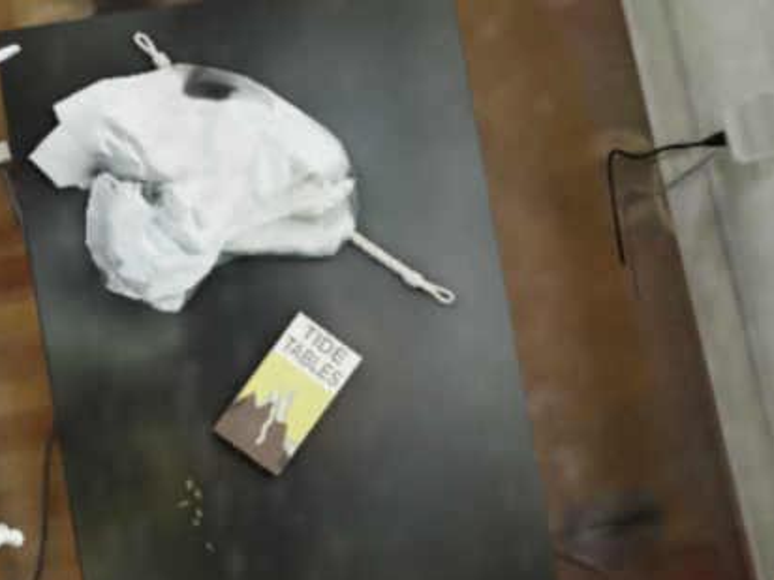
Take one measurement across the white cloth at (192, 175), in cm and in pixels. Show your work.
Physical size ≈ 29.5 cm
Opposite edges: (86, 215), (324, 128)
Size in pixels = √((324 - 86)² + (215 - 128)²) = 253 px
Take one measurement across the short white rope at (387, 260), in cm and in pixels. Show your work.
Physical size ≈ 14.6 cm
Opposite edges: (349, 236), (452, 302)
Size in pixels = √((452 - 349)² + (302 - 236)²) = 122 px
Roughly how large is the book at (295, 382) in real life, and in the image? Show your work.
Physical size ≈ 17.1 cm
Opposite edges: (244, 453), (330, 335)
Size in pixels = √((330 - 244)² + (453 - 335)²) = 146 px
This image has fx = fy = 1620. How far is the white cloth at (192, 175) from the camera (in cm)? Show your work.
Distance from the camera = focal length × physical size / size in pixels = 1620 × 29.5 / 253 = 188.9 cm
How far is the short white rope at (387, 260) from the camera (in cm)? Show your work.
Distance from the camera = focal length × physical size / size in pixels = 1620 × 14.6 / 122 = 193.9 cm
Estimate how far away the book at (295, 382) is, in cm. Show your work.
Distance from the camera = focal length × physical size / size in pixels = 1620 × 17.1 / 146 = 189.7 cm
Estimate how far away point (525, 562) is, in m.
1.935
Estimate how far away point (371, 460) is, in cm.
191.9
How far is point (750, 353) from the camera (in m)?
2.305
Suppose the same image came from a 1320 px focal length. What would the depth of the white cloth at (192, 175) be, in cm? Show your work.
Distance from the camera = focal length × physical size / size in pixels = 1320 × 29.5 / 253 = 153.9 cm
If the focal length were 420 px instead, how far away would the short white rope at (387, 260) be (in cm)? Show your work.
Distance from the camera = focal length × physical size / size in pixels = 420 × 14.6 / 122 = 50.3 cm
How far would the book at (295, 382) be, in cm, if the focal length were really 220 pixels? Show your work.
Distance from the camera = focal length × physical size / size in pixels = 220 × 17.1 / 146 = 25.8 cm
